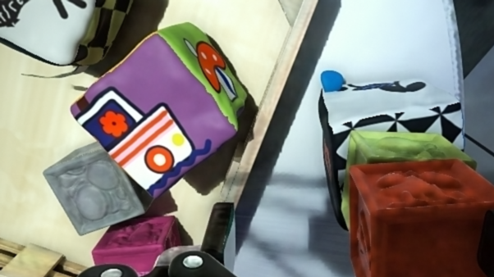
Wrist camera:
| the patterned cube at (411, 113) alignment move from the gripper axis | 5.3 centimeters right, 1.5 centimeters up. |
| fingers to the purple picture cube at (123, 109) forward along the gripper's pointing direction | 11.0 centimeters. |
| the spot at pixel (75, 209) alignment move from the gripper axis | 17.1 centimeters left, 6.3 centimeters down. |
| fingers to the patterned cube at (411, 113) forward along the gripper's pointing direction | 11.1 centimeters. |
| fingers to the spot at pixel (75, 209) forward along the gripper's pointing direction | 14.0 centimeters. |
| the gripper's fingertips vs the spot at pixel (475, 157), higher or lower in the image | Lower. |
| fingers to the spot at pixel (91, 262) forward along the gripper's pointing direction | 19.2 centimeters. |
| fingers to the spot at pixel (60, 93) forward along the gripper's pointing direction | 19.2 centimeters. |
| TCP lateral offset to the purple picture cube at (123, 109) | 11.9 centimeters left. |
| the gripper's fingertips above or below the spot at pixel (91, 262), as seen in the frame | Above. |
